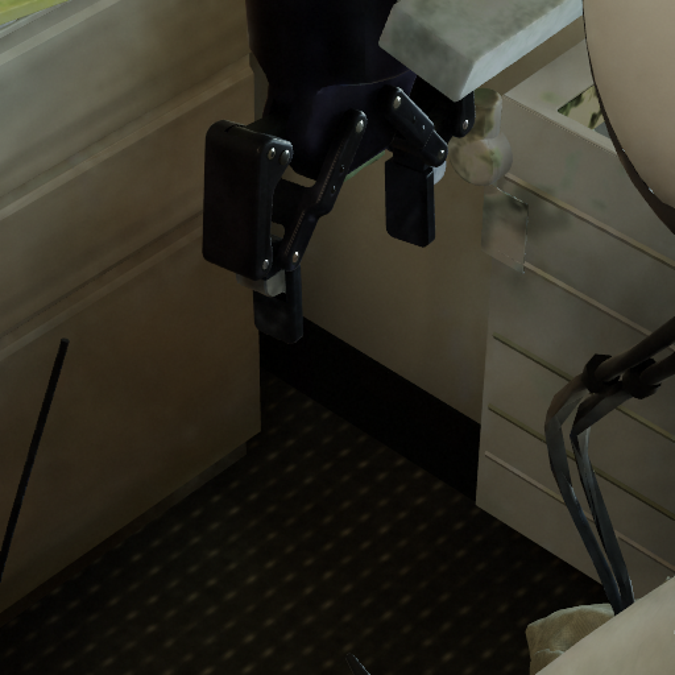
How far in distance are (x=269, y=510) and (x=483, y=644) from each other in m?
0.259

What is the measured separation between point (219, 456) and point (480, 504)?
0.298 m

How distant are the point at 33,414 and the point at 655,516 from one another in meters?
0.532

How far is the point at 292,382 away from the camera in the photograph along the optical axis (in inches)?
96.74

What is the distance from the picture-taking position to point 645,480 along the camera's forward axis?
6.447 ft

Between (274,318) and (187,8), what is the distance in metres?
1.004

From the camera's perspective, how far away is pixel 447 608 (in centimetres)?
224.0

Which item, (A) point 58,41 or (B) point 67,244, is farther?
(B) point 67,244

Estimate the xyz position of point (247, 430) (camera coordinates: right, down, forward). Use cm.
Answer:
(-8.7, 8.9, 232.9)

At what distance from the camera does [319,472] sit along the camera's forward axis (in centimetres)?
237.0

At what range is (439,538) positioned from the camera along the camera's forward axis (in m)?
2.306

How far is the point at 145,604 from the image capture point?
2.239 metres

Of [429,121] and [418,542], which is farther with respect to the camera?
[418,542]

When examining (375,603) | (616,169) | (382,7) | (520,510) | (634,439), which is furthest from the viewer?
(375,603)

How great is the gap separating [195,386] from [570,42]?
511 mm

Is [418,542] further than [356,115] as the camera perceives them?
Yes

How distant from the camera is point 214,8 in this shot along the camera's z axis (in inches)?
77.89

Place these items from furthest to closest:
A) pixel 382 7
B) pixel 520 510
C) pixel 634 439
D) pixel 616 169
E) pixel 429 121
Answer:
pixel 520 510
pixel 634 439
pixel 616 169
pixel 429 121
pixel 382 7

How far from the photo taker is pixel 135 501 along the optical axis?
2.245 m

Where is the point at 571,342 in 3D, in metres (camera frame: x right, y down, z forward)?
(0.187, 0.004, 1.941)

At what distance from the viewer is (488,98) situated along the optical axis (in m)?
1.847

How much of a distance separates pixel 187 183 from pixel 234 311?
184 mm

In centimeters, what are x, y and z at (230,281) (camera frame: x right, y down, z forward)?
(-9.7, -5.1, 219.0)
